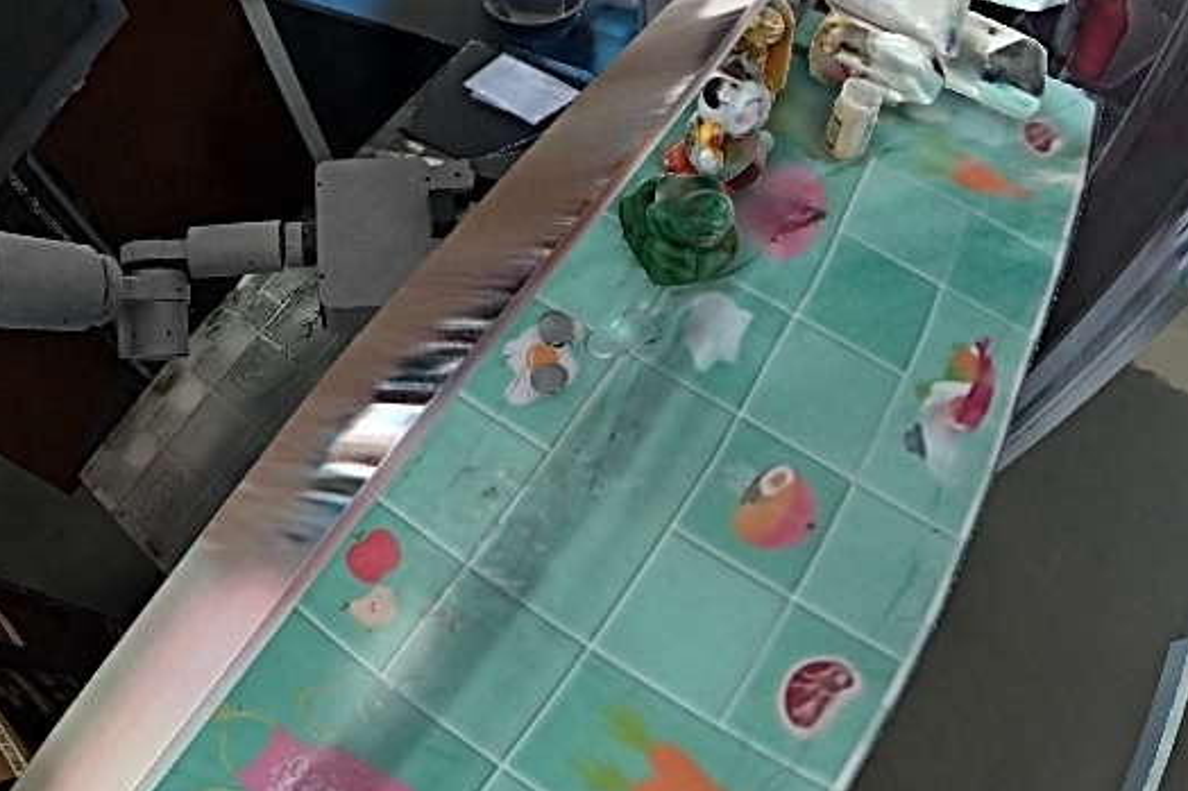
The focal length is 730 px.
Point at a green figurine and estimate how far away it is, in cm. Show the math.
Location: (703, 236)
Edge pixels: (667, 174), (692, 283)
Size in the image = √((692 - 667)² + (283 - 174)²) = 112 px
Actual size ≈ 8.8 cm
Distance = focal length × actual size / size in the image = 730 × 8.8 / 112 = 57.4 cm
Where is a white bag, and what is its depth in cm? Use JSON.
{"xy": [935, 1], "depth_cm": 56.6}
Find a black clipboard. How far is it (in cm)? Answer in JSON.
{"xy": [497, 130], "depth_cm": 103.3}
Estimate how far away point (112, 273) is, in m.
0.539
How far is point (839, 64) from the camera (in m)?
0.636
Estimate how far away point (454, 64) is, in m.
1.125
